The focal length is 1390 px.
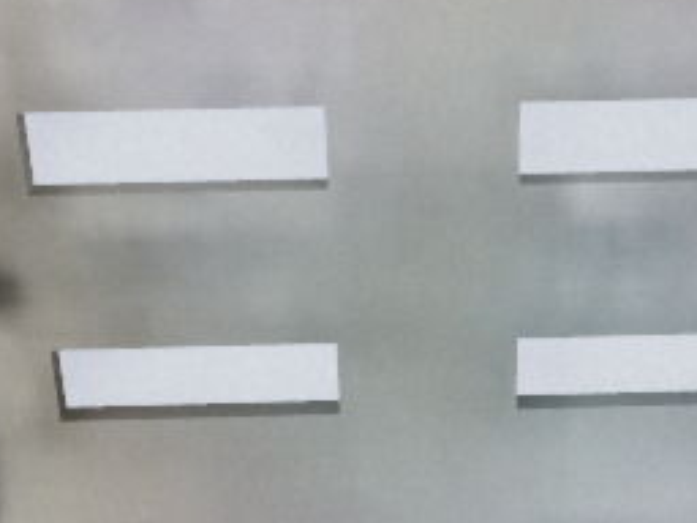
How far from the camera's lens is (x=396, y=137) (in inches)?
3.40

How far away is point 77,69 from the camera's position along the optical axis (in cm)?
8.5

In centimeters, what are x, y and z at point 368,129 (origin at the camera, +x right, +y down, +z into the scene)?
(0.1, -0.8, 8.6)

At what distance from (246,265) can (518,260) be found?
0.02 m

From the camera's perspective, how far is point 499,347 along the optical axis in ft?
0.30

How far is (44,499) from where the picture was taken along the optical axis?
0.326 feet

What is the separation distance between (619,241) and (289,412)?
0.03m

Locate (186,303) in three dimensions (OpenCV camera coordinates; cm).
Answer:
(-1.1, 0.3, 9.2)

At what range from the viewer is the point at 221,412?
0.316 feet

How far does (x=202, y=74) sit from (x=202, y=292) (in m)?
0.01

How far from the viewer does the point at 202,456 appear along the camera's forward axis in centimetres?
9.7

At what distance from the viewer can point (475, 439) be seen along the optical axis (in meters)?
0.10

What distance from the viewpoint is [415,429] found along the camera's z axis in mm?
96

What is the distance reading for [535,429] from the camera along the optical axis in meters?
0.10

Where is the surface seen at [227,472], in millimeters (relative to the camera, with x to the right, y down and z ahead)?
(-8, 15, 98)
